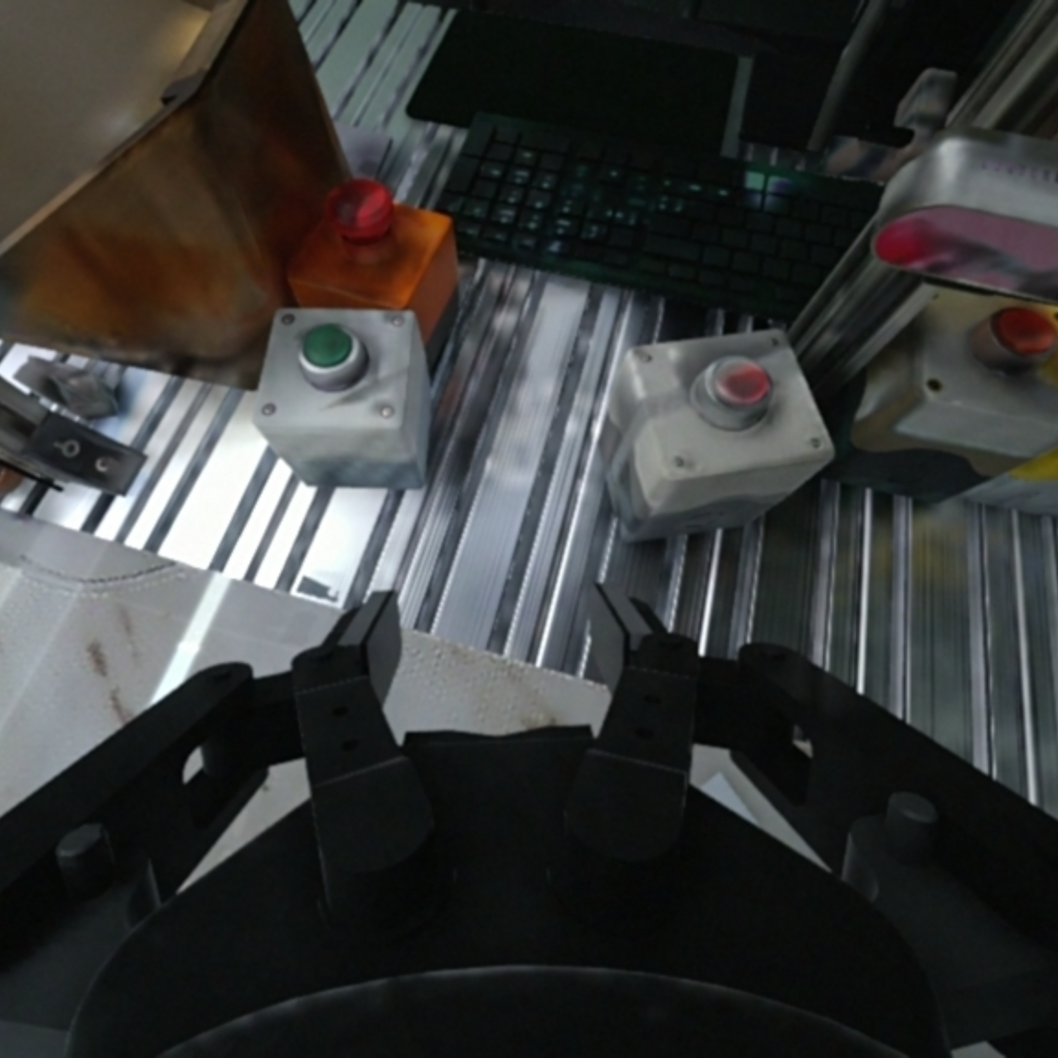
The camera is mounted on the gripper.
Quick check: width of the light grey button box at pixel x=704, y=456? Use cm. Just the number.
10.8

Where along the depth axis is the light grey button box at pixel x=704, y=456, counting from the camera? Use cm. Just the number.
21.4

